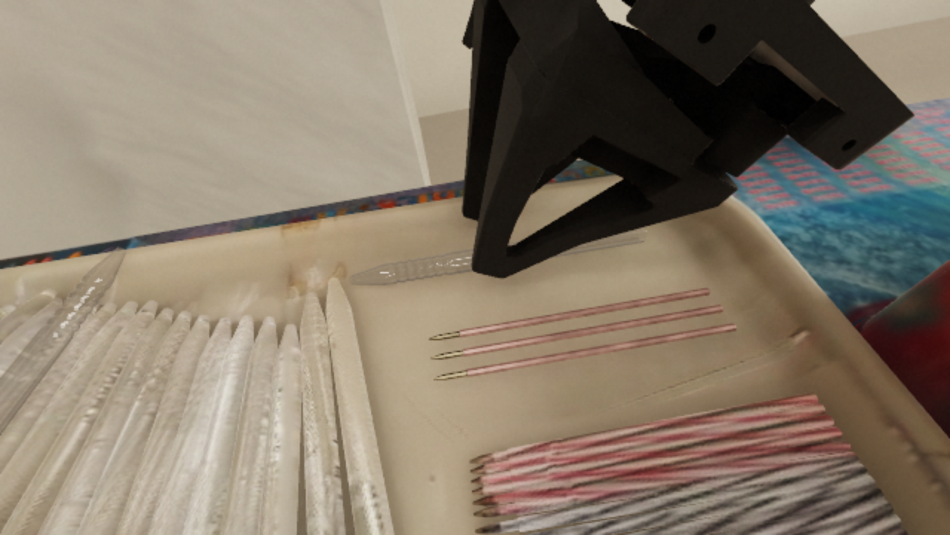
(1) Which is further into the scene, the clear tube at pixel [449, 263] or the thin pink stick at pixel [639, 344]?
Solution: clear tube
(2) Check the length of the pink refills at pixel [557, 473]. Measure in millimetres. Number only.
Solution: 107
